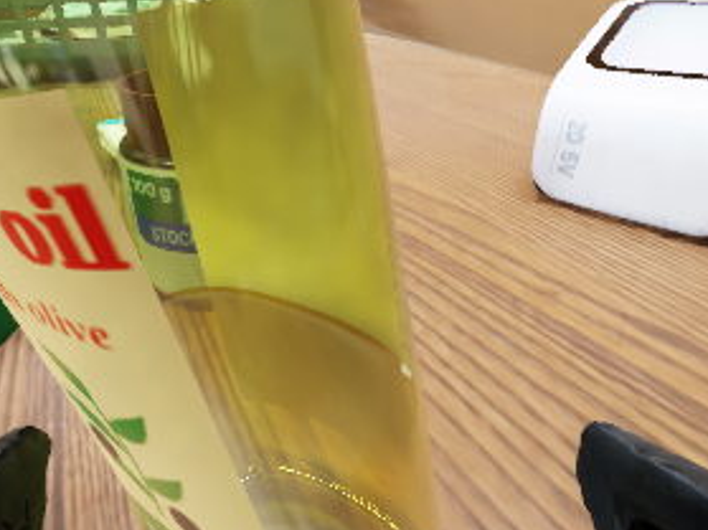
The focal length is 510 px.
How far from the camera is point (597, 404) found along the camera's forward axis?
6.46 inches

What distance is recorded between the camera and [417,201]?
0.272m

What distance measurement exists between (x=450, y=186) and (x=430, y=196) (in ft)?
0.060

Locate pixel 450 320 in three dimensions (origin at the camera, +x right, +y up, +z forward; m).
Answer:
(0.033, -0.017, 0.193)

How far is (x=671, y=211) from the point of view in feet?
0.777

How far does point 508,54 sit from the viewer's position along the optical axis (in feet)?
1.770

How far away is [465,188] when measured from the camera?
0.285 m

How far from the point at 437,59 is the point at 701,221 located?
0.414m

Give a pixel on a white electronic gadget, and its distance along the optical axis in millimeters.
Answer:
[663, 143], 225 millimeters

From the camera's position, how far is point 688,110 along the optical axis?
219 mm

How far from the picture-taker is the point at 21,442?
0.085 meters

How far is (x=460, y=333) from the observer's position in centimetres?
18.8

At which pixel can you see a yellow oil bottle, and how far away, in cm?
(110, 16), 3.0 cm

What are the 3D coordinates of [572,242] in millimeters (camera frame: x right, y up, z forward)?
(95, 14, 239)

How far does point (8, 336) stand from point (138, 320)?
174 millimetres
